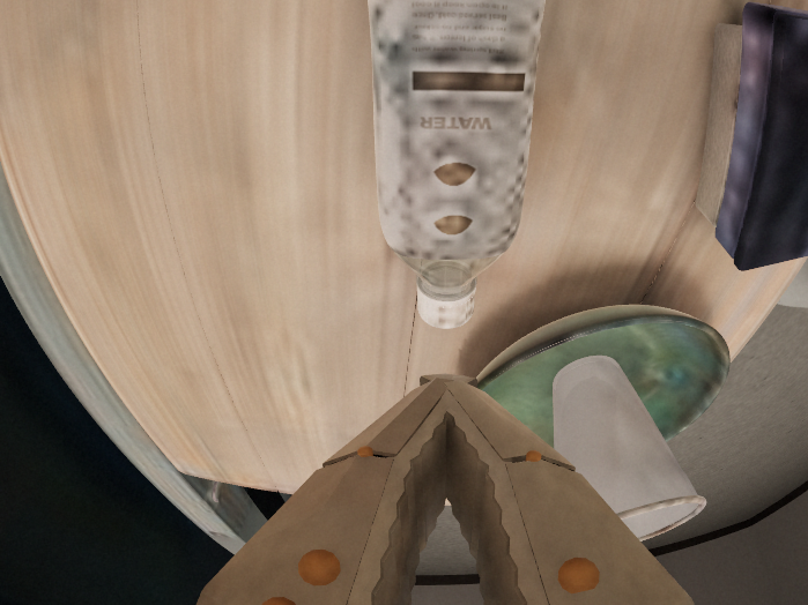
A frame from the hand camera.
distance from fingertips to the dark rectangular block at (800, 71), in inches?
7.3 inches.
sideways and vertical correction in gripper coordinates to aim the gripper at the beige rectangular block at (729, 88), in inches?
5.2 inches to the right and 4.1 inches up.
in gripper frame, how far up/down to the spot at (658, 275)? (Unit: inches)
0.7 inches down.
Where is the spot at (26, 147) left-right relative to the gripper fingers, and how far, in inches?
10.3 inches to the left.
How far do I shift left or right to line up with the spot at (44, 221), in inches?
10.9 inches to the left.
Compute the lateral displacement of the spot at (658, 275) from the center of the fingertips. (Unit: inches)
5.4 inches to the right.
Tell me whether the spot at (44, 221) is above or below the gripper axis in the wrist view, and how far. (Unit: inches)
1.5 inches up.
